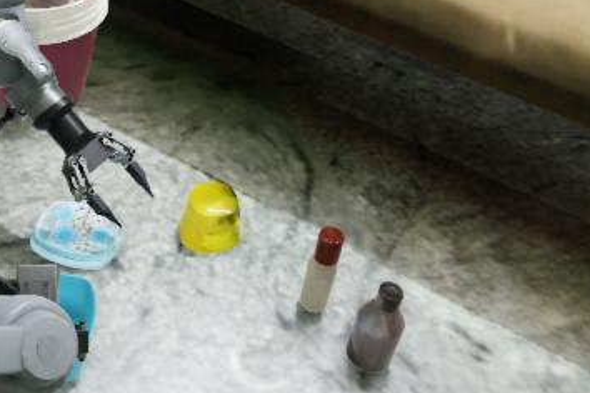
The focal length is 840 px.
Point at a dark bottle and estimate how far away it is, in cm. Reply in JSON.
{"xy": [377, 328], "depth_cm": 113.5}
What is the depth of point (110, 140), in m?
1.251
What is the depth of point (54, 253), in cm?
128.4
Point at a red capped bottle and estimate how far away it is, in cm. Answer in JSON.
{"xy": [320, 282], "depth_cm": 121.7}
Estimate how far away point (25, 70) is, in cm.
118.9
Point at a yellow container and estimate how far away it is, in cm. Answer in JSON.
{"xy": [217, 217], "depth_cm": 130.5}
